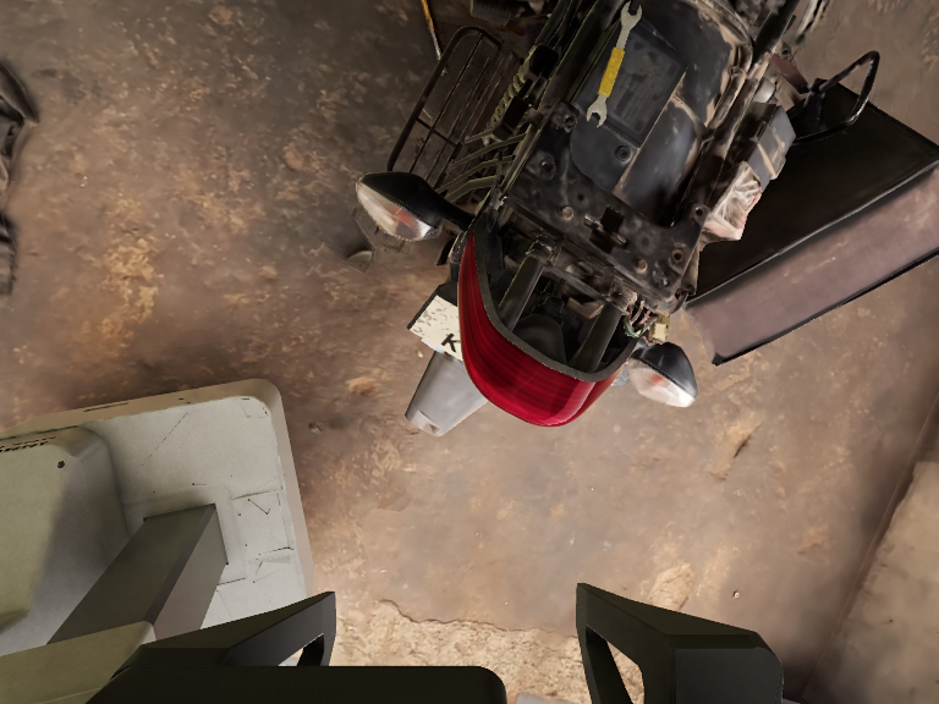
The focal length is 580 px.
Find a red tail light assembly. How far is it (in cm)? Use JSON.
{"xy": [506, 322], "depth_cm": 51.4}
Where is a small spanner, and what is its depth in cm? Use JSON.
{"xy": [616, 53], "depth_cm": 57.1}
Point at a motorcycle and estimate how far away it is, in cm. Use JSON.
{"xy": [547, 142], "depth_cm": 54.9}
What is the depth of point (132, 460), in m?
1.01
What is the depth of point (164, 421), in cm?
101.3
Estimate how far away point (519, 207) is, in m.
0.55
